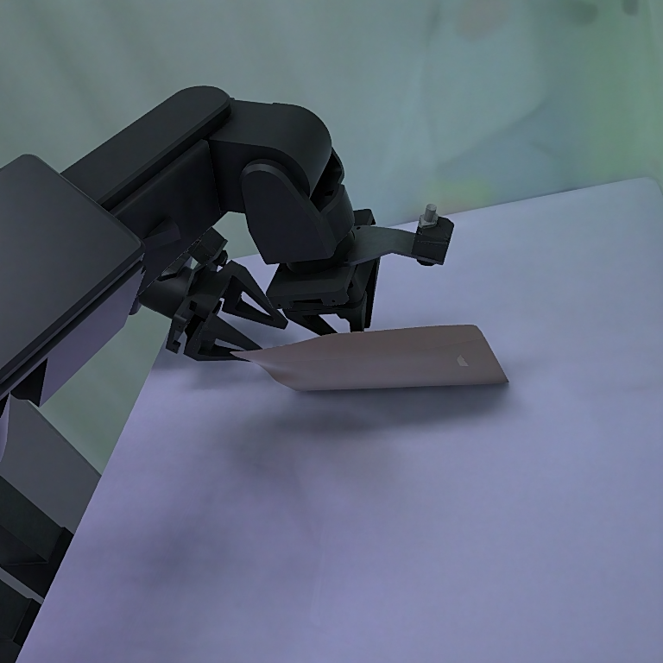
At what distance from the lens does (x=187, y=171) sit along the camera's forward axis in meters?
0.410

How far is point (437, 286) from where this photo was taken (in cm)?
71.6

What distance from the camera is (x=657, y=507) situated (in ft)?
1.511

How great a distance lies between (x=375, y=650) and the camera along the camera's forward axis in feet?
1.495

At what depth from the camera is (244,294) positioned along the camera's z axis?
0.833 m

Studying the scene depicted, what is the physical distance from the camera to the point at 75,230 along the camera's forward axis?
328mm

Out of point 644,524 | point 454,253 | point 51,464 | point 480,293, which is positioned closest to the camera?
point 644,524

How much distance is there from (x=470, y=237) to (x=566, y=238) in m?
0.108

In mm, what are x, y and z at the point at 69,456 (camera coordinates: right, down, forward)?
(-766, 365, 1891)

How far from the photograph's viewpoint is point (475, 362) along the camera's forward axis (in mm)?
540

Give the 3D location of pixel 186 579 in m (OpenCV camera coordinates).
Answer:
(-0.123, 0.211, 0.551)

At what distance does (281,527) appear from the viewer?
556 mm

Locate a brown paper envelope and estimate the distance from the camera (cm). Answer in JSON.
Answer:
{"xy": [385, 355], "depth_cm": 52.7}

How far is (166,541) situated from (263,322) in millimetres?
246

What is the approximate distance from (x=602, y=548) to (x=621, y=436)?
0.098 metres

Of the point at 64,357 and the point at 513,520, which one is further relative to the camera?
the point at 513,520

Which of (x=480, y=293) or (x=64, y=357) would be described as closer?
(x=64, y=357)

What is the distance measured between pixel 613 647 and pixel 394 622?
14.4 cm
